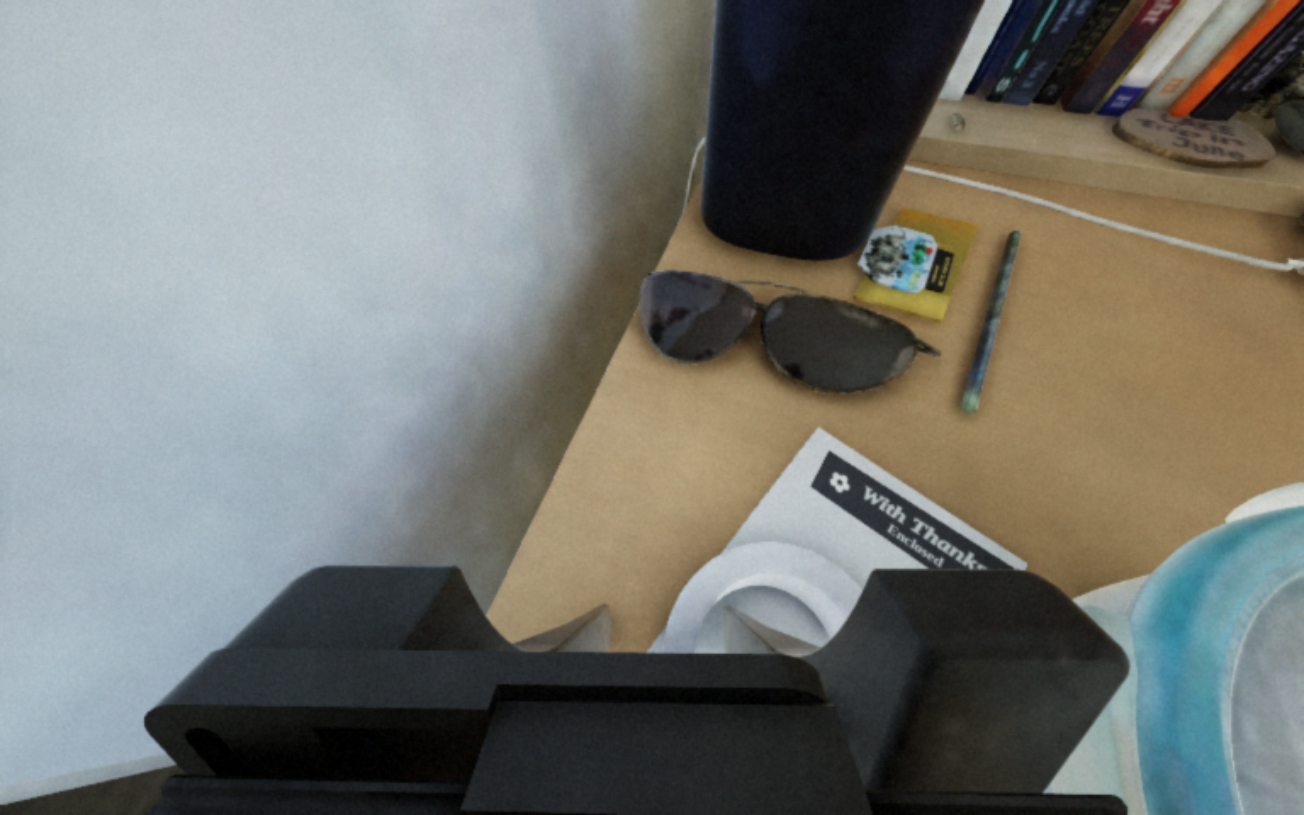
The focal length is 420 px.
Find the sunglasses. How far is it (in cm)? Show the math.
Location: (691, 328)
Opposite edges: (640, 305), (913, 360)
Apparent span = sqrt((913 - 640)**2 + (360 - 305)**2) = 278 px
Actual span ~ 14.4 cm
Distance = focal length * actual span / apparent span = 420 * 14.4 / 278 = 21.8 cm
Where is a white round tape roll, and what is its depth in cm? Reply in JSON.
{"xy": [710, 583], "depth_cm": 14.6}
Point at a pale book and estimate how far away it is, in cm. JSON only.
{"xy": [1180, 77], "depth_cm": 28.8}
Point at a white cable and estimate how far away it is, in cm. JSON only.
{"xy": [1077, 213], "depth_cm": 28.1}
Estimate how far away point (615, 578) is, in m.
0.17
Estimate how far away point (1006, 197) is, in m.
0.30
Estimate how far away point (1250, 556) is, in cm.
9.4
